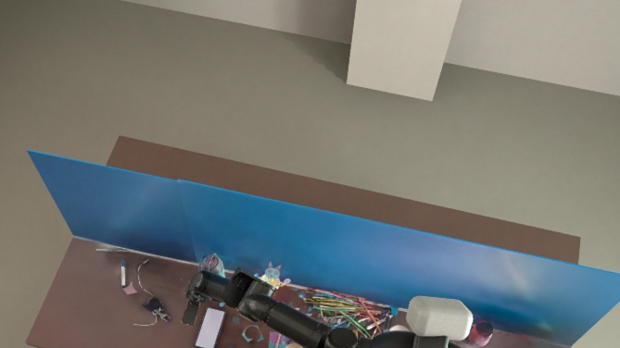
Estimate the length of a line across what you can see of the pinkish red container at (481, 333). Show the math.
True size ≈ 10.3 cm
Endpoints: (471, 343), (491, 324)
Size in pixels = sqrt((491 - 471)^2 + (343 - 324)^2) = 28 px
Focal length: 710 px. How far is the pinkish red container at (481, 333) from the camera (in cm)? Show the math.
Depth = focal length * true size / size in pixels = 710 * 10.3 / 28 = 261.2 cm
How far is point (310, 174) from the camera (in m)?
3.78
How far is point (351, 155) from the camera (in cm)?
382.9
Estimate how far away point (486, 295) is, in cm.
236.4
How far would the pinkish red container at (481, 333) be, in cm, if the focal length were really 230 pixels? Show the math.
Depth = focal length * true size / size in pixels = 230 * 10.3 / 28 = 84.6 cm
